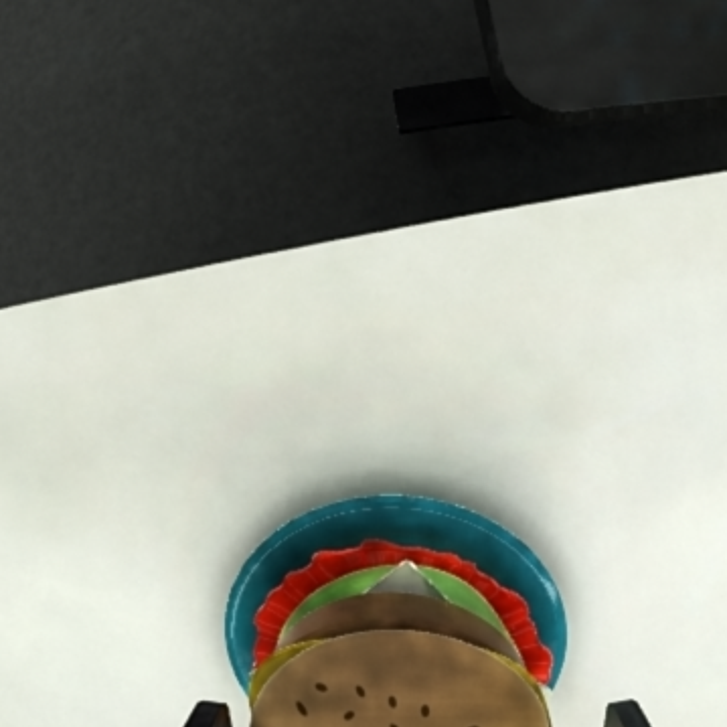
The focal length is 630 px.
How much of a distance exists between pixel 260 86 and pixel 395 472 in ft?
2.953

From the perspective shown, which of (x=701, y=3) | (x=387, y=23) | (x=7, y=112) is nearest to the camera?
(x=701, y=3)

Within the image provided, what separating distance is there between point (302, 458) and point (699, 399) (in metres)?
0.117

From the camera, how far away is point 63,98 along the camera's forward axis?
0.945 meters

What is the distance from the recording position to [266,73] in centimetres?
91.8

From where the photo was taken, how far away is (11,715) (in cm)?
19.8

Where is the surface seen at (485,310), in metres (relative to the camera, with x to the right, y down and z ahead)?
(0.033, -0.014, 0.167)

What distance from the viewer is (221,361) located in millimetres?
174

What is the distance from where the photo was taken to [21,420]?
7.14 inches

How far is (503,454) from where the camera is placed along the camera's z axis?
0.172 metres

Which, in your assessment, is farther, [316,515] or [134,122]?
[134,122]

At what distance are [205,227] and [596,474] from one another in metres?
0.879

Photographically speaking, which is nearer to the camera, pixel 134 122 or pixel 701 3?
pixel 701 3

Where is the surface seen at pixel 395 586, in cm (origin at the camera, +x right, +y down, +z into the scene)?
(0.7, 5.3, 14.3)

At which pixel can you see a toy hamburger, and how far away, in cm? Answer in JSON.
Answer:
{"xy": [391, 725], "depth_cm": 11.2}

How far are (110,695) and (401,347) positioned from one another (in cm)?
16.3

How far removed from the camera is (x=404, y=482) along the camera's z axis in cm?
17.4

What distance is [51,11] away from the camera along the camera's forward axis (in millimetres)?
929
